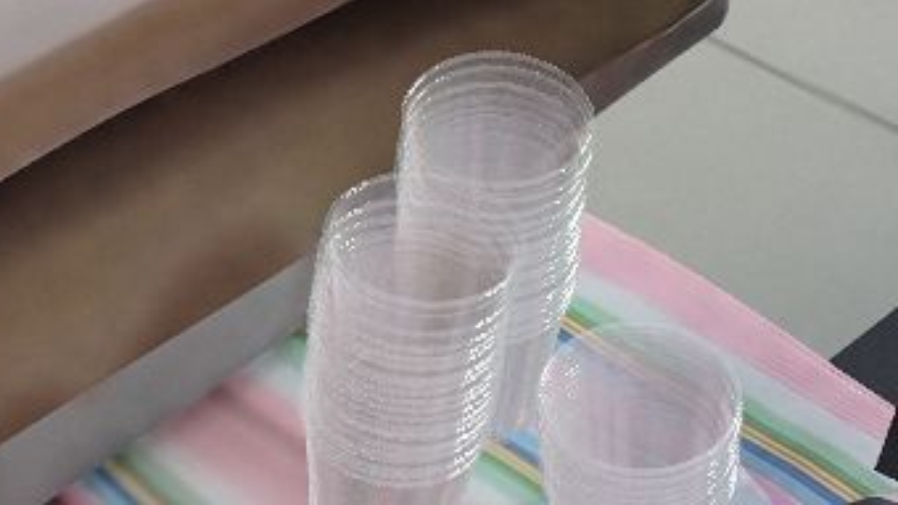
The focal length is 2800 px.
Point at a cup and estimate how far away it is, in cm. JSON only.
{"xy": [497, 112], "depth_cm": 100.5}
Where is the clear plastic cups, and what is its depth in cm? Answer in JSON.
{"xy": [677, 416], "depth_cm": 95.5}
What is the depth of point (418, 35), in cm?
109.2
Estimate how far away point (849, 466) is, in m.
1.031
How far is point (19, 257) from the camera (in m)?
1.000
